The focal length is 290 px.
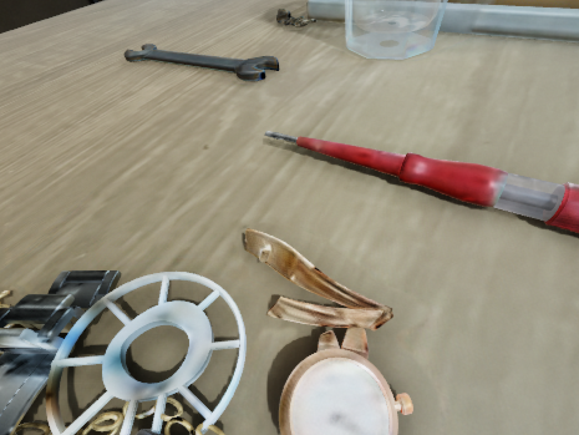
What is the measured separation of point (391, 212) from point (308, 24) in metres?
0.223

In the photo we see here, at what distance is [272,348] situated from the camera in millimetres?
73

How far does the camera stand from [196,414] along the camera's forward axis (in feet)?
0.214

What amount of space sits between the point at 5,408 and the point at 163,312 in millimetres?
36

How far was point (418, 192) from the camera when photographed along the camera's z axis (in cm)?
10.5

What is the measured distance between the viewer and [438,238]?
0.090 meters

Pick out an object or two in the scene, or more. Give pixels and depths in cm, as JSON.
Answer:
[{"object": "rose gold watch", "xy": [346, 430], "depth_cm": 5.3}, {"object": "white spoked ring", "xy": [162, 315], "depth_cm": 7.6}]

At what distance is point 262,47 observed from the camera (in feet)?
0.733

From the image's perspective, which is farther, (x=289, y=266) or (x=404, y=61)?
(x=404, y=61)

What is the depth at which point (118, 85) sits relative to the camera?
0.202 meters

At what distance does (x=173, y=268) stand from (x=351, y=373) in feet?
0.210

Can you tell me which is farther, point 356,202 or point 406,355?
point 356,202

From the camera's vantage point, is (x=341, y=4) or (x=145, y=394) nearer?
(x=145, y=394)

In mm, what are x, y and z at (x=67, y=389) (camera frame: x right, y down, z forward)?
(-56, 44, 73)

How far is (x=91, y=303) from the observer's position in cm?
8.5

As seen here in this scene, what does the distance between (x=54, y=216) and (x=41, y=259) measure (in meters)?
0.023

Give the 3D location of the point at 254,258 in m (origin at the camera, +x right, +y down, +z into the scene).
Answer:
(-0.011, 0.014, 0.093)

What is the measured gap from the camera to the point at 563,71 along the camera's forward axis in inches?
6.06
